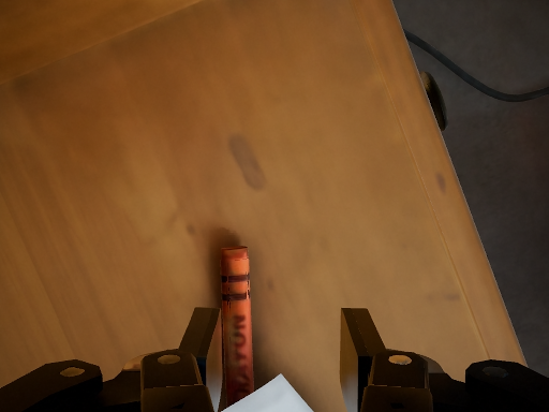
[INFO] the spot at pixel [491, 9] z-depth (cm): 93.0
[INFO] the orange crayon seen at [234, 279] ↔ the spot at pixel [493, 388] distance (cm): 11.5
[INFO] Distance (the spot at pixel [56, 53], the spot at pixel [356, 402]) (cm): 14.6
[INFO] depth of the spot at pixel [419, 411] (cm): 10.7
[INFO] the orange crayon seen at [234, 279] vs the spot at pixel [493, 388] farther: orange crayon seen at [234, 279]
[INFO] camera-nearest of the spot at pixel [356, 402] and the spot at pixel [413, 61]: spot at pixel [356, 402]
